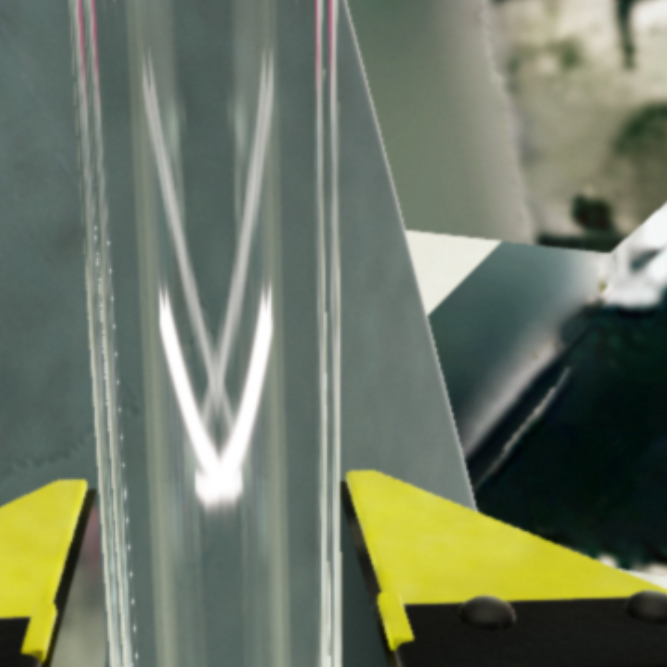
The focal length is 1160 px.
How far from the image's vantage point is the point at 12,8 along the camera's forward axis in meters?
0.32

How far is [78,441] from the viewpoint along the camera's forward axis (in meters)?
0.35

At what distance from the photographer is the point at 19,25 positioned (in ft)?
1.06

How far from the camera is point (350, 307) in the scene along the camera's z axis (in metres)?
0.47

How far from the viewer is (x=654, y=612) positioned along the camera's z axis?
7.7 centimetres

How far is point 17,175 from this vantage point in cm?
32.6

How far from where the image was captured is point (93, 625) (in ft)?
0.33

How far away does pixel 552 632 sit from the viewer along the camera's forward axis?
7.6 cm

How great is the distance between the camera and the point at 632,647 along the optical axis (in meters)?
0.07
